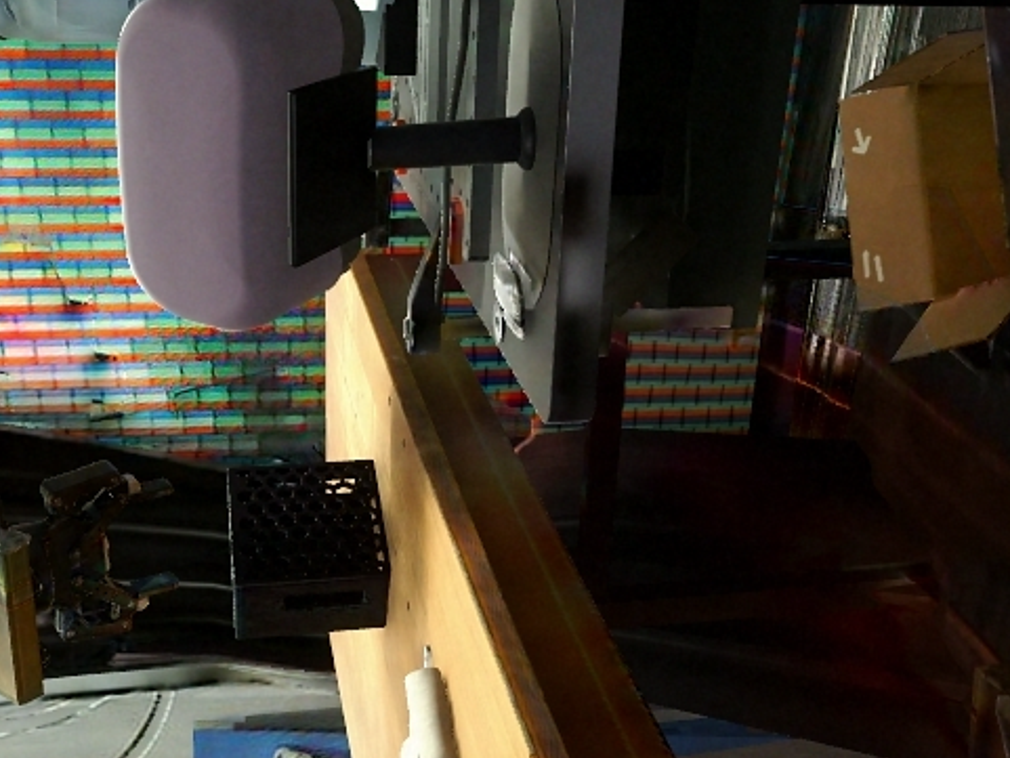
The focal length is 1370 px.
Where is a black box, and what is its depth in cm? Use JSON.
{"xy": [286, 549], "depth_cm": 127.3}
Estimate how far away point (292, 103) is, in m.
0.61
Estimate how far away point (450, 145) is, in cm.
69.2
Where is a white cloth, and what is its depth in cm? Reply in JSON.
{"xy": [427, 702], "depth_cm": 91.9}
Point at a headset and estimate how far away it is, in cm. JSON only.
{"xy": [244, 28], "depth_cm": 59.7}
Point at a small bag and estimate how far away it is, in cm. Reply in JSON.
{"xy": [513, 309], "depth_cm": 74.7}
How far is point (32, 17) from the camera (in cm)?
86.5
